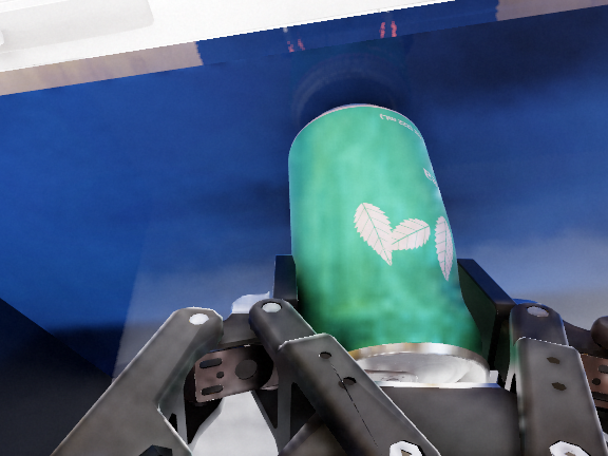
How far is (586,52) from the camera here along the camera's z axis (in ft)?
0.58

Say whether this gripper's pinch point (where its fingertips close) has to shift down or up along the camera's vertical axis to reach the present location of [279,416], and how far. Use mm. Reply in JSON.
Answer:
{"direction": "down", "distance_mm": 25}

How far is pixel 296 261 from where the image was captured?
0.15 metres

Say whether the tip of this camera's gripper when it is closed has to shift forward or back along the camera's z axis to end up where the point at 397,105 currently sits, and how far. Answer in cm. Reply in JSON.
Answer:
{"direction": "forward", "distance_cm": 2.2}

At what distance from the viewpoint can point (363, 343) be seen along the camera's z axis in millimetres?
120

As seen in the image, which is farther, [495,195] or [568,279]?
[568,279]

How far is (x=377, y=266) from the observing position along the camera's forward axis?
13.0cm

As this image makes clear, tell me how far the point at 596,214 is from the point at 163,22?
79.9 cm

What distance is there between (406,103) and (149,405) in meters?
0.16

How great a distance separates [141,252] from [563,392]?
0.798 ft

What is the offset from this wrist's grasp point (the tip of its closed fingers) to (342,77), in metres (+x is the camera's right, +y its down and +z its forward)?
(-0.009, -0.077, 0.011)

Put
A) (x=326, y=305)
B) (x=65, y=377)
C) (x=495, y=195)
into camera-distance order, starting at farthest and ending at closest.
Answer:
(x=65, y=377) > (x=495, y=195) > (x=326, y=305)

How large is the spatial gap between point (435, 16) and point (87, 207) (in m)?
0.19

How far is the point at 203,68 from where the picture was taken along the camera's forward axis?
0.18m

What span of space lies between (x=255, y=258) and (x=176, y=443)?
8.33 inches

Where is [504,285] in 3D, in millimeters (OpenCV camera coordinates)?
(134, 39, 318)

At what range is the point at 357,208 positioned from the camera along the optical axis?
14.4 centimetres

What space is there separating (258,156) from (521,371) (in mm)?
152

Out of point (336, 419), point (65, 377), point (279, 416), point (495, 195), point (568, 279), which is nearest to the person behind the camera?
point (336, 419)

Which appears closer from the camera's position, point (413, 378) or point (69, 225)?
point (413, 378)

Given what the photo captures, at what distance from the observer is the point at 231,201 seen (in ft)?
0.80

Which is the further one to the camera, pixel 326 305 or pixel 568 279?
pixel 568 279

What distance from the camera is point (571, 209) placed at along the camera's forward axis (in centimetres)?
25.3

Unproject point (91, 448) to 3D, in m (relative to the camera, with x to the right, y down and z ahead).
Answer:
(-0.035, 0.036, 0.074)

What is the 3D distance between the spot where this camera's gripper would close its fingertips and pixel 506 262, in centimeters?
15.9

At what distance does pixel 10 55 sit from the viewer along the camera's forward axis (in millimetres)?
877

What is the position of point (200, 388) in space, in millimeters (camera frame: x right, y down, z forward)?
(-26, 40, 113)
